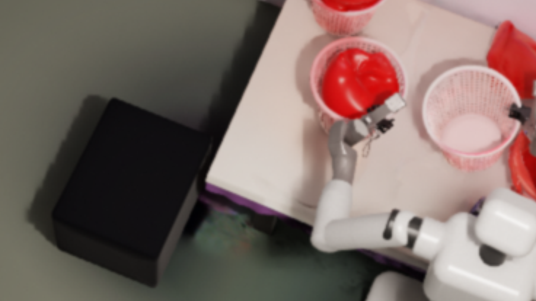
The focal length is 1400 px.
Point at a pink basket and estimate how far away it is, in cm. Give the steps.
Position in the image: (462, 134)
Edge pixels: (435, 79), (504, 148)
Size in the image = sqrt((504 - 435)**2 + (148 - 79)**2) = 98 px
True size ~ 30.1 cm
Depth = focal length * true size / size in the image = 1400 * 30.1 / 98 = 430.0 cm
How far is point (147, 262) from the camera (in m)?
4.384
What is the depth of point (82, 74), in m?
4.927
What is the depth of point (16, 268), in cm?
458.6
